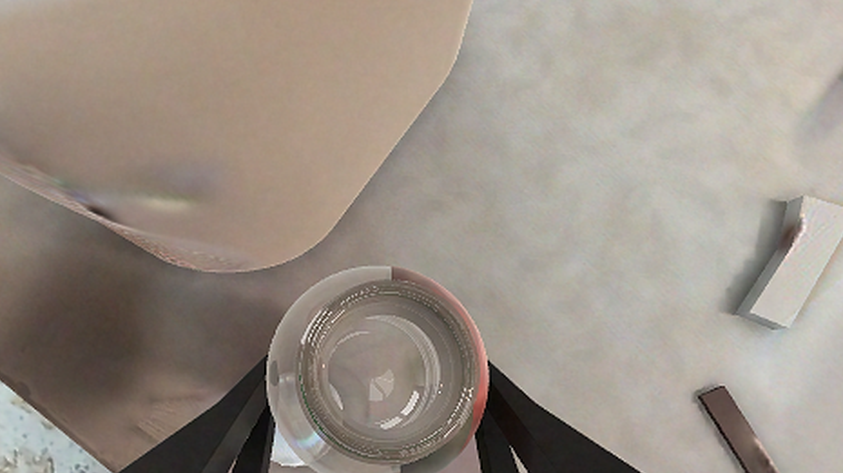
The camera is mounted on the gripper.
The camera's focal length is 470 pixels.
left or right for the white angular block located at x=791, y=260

right

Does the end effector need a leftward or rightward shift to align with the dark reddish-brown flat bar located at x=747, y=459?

right

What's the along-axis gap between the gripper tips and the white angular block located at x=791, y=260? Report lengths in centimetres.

15 centimetres

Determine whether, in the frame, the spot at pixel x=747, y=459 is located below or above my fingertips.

below

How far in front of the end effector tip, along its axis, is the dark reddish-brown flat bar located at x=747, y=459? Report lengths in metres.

0.07 metres

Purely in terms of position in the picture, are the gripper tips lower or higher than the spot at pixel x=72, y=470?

higher

